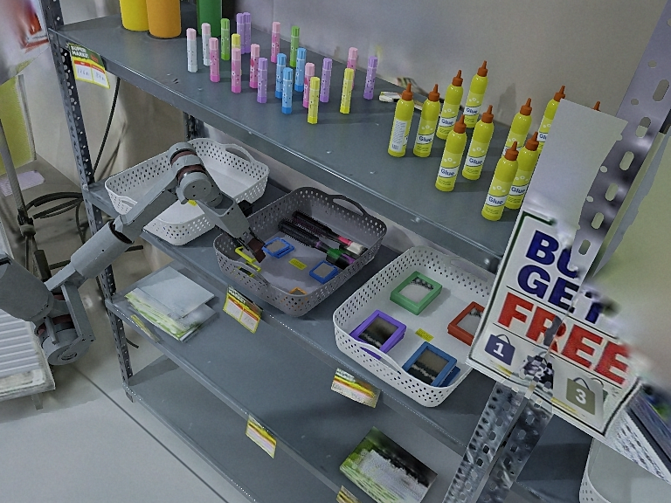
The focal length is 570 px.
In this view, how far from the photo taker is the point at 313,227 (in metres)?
1.357

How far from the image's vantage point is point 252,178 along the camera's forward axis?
1.490 meters

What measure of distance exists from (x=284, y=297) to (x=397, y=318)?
241 millimetres

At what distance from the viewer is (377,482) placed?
1.291 meters

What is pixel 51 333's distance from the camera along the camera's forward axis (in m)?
0.916

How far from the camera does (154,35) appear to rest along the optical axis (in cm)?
120.4

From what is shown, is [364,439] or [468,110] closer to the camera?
[468,110]

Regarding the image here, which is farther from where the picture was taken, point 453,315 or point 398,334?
point 453,315

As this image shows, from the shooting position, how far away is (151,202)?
3.007 ft

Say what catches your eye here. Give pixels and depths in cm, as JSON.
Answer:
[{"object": "purple stick", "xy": [261, 71], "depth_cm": 97.8}, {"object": "yellow glue bottle", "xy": [456, 95], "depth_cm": 92.8}, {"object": "grey basket", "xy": [273, 287], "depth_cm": 110.4}]

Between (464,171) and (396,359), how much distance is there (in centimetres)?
39.7

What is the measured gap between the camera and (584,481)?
34.03 inches

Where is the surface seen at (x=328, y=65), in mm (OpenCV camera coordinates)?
(-11, -326, 1000)

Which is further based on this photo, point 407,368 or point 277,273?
point 277,273

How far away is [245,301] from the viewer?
1182mm

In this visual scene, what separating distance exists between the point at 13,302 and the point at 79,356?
177 millimetres

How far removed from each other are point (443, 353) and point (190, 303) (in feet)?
2.827

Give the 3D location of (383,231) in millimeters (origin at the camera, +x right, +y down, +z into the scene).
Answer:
(109, -45, 1307)
